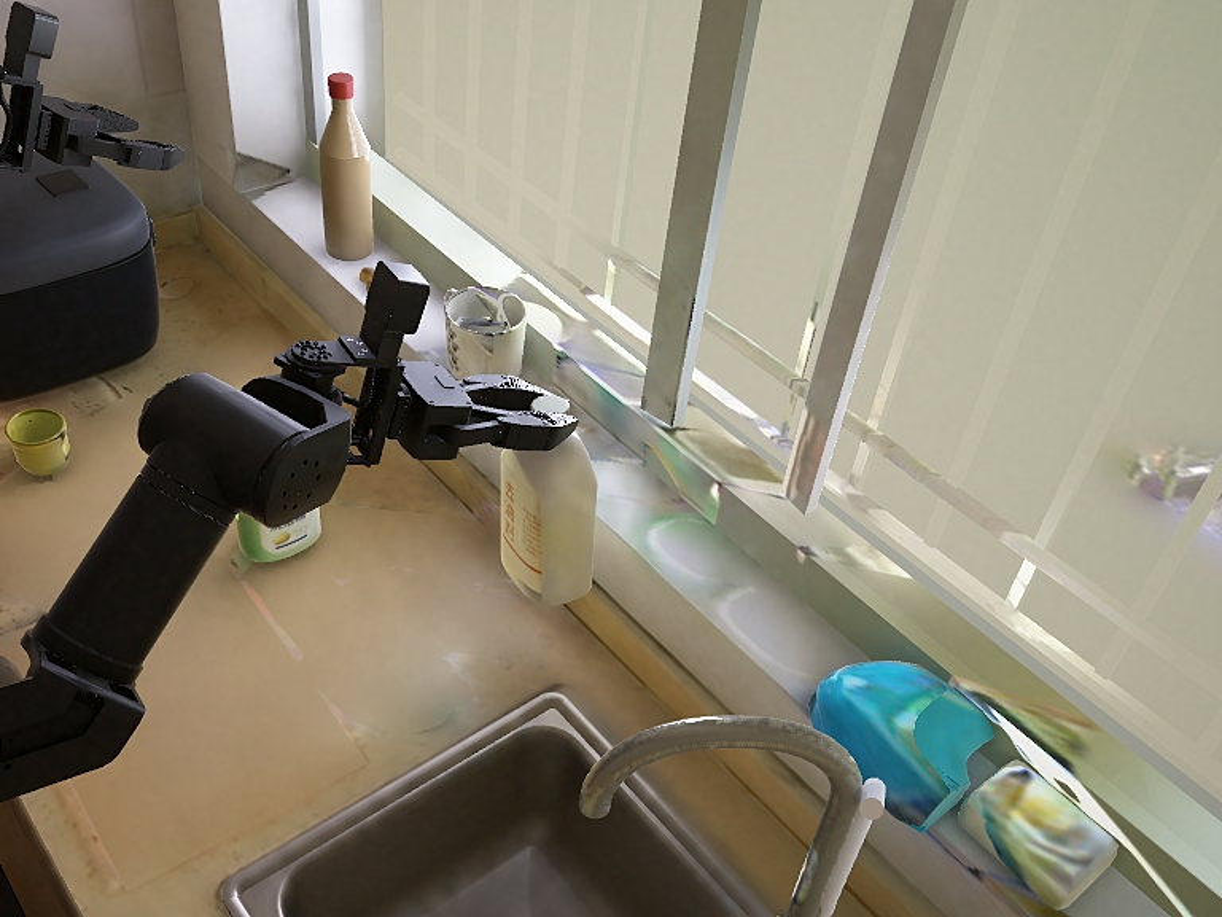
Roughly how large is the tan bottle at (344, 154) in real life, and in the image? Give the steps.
Real span ≈ 24.5 cm
Opposite edges: (341, 71), (348, 260)
Span in pixels = √((348 − 341)² + (260 − 71)²) = 189 px
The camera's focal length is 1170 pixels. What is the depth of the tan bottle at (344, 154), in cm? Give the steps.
Depth = focal length × real span / span in pixels = 1170 × 24.5 / 189 = 151.7 cm
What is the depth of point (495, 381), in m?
1.09
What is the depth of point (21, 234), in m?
1.39
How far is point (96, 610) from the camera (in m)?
0.82
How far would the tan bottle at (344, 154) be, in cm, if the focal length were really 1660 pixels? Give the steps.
Depth = focal length × real span / span in pixels = 1660 × 24.5 / 189 = 215.2 cm
